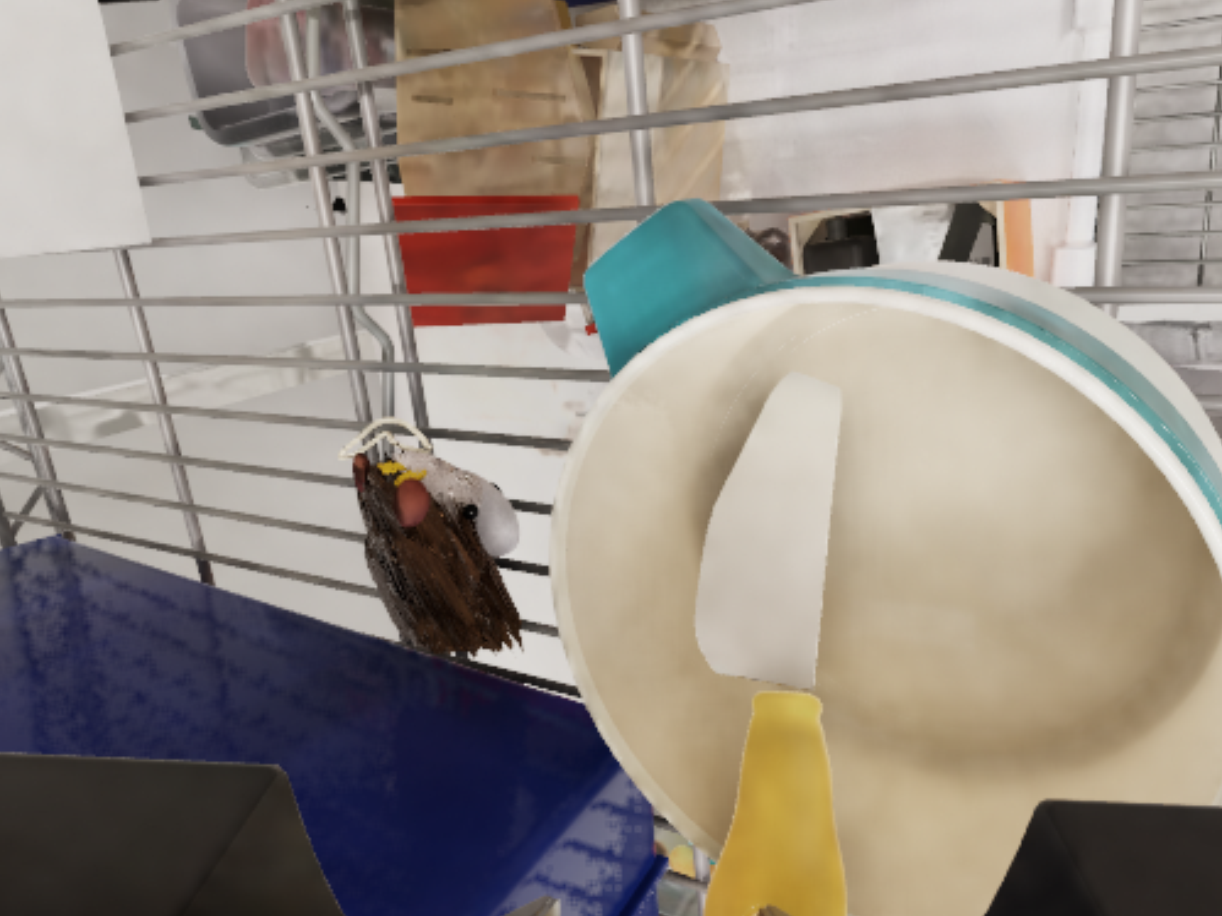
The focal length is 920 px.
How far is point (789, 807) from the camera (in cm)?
17.4
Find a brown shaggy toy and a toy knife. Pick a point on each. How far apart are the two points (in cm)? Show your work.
Brown shaggy toy: pixel (446, 584), depth ≈ 24.6 cm
Toy knife: pixel (762, 608), depth ≈ 19.3 cm
Offset across the image ≈ 8.0 cm
Depth offset = 24.6 - 19.3 = 5.3 cm
Straight-line distance = √(offset across the image² + depth offset²) = √(8.0² + 5.3²) = 9.6 cm
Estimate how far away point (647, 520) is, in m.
0.211
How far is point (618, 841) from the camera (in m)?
0.251
